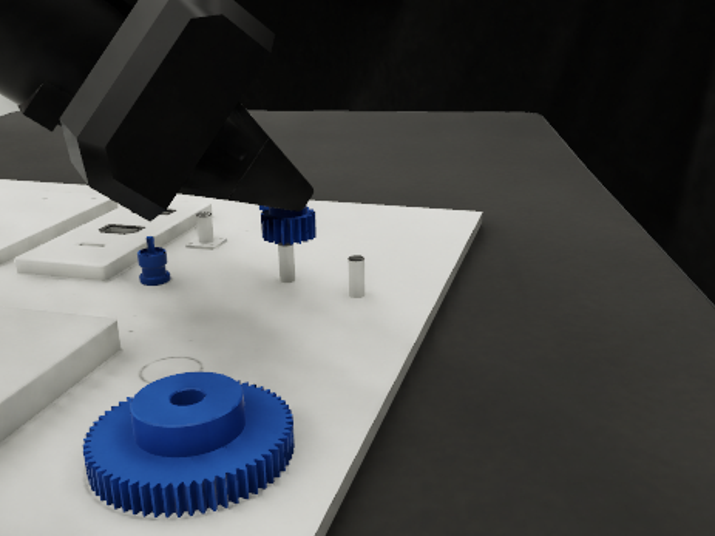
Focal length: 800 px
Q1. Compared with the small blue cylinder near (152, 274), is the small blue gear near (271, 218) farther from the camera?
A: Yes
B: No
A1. B

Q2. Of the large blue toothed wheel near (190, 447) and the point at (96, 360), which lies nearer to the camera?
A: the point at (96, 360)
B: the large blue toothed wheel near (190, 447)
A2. B

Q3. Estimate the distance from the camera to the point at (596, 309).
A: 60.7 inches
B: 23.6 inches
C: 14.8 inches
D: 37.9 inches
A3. C

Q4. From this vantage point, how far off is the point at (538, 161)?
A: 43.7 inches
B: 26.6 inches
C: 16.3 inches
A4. B

